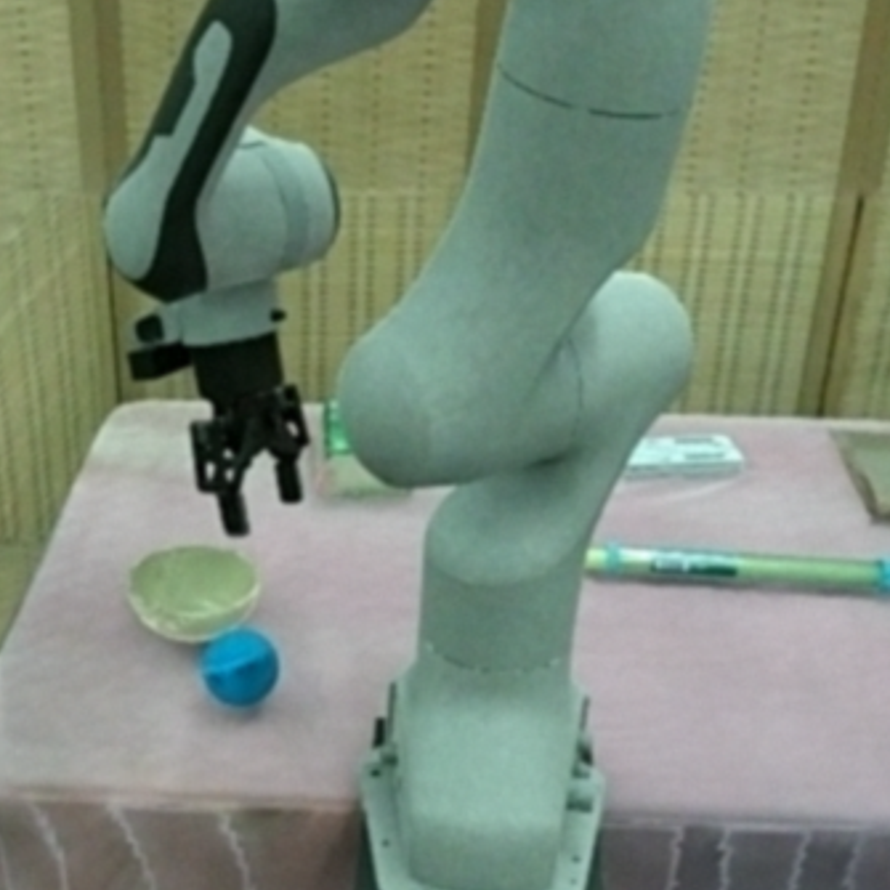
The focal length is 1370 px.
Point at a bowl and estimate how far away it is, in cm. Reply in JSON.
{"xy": [171, 596], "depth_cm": 126.1}
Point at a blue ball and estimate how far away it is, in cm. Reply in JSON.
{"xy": [229, 670], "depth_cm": 111.2}
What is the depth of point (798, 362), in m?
1.95
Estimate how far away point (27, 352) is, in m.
1.93
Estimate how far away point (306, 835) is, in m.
1.06
